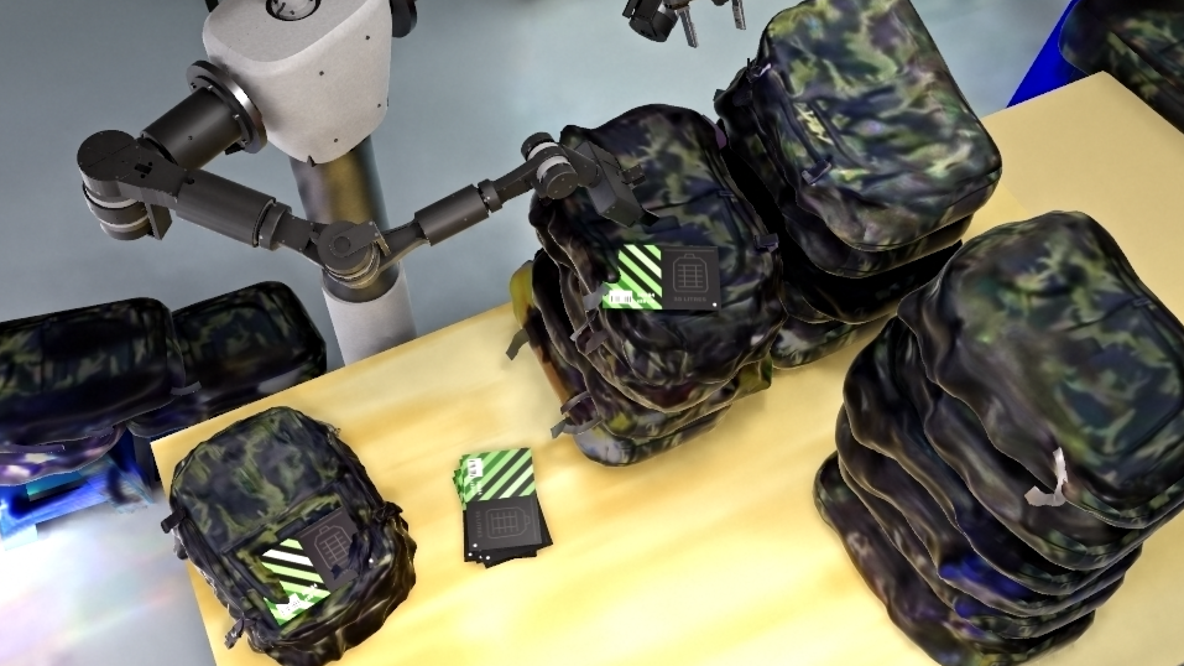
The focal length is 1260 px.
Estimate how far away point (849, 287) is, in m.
2.293
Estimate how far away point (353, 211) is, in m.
2.388
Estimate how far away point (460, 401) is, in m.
2.550
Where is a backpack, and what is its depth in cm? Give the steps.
Location: (1106, 368)
Endpoints: (967, 241), (1178, 504)
Span in the image = √((1178 − 967)² + (504 − 241)²) = 337 px
Physical span ≈ 46.7 cm
Distance from the camera = focal length × physical span ÷ span in the image = 1260 × 46.7 ÷ 337 = 174.6 cm
